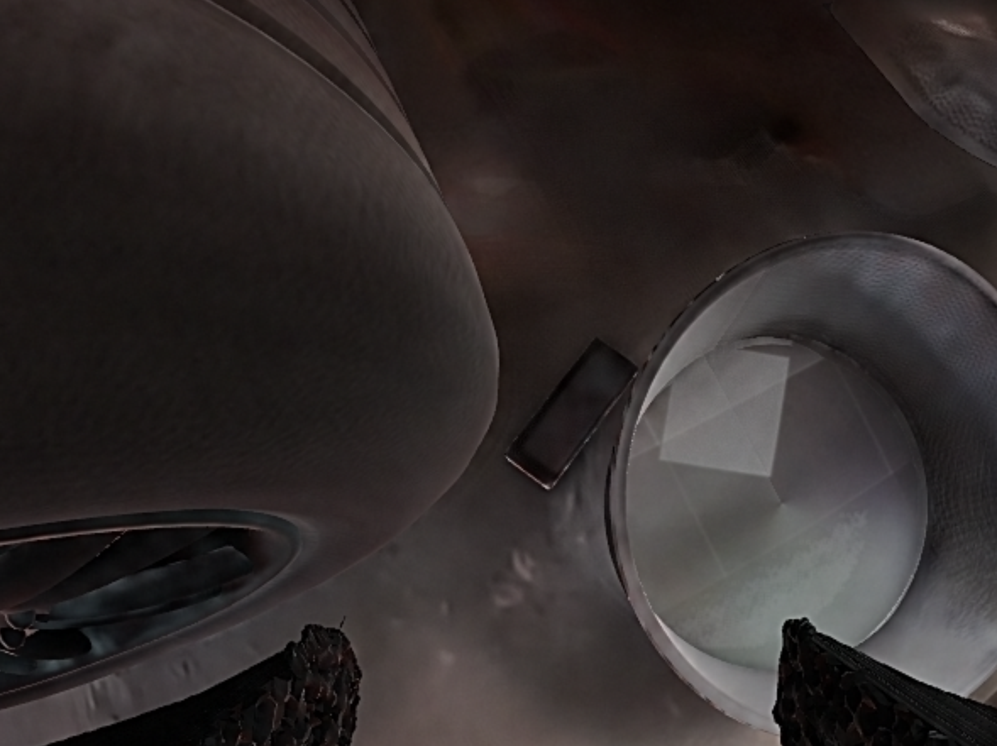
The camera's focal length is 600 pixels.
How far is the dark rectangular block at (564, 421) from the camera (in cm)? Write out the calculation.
Real span ≈ 15.1 cm
Endpoints: (526, 473), (617, 351)
Apparent span = √((617 - 526)² + (473 - 351)²) = 152 px
Distance from the camera = focal length · real span / apparent span = 600 · 15.1 / 152 = 59.6 cm
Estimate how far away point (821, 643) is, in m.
0.08
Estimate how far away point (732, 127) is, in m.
0.70
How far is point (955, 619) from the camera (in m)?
0.33
